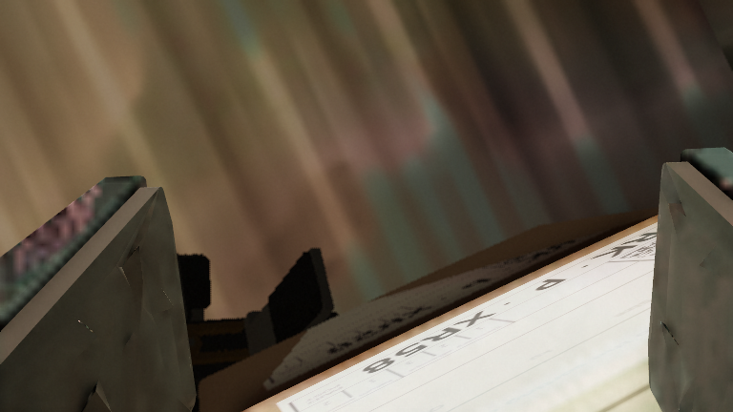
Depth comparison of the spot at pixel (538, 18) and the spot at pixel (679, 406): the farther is the spot at pixel (538, 18).
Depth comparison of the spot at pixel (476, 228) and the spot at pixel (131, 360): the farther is the spot at pixel (476, 228).
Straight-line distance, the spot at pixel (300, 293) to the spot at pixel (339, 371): 2.0cm.
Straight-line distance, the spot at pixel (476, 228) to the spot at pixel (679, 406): 12.2cm.
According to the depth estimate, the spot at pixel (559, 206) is 19.8cm from the camera.
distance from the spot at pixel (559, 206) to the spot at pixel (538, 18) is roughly 4.8cm
